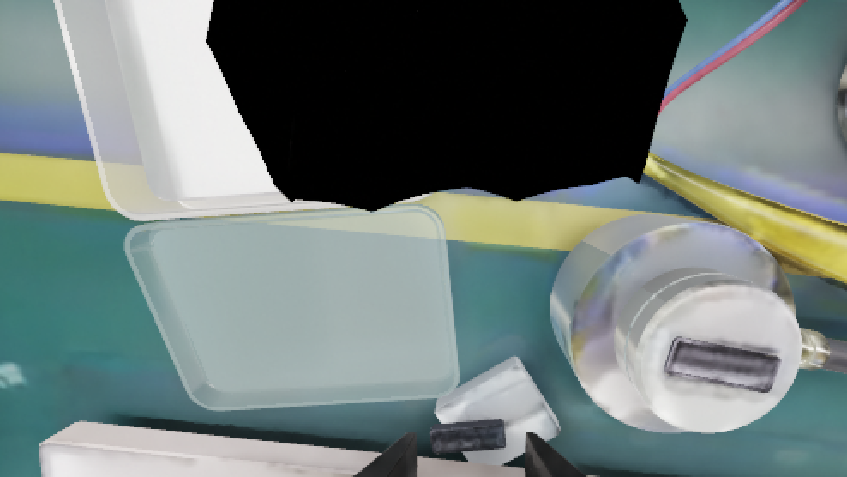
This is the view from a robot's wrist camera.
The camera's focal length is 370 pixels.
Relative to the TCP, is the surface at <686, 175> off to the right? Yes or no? Yes
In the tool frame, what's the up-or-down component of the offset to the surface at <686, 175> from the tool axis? 8 centimeters up
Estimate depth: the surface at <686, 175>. Approximately 11 centimeters
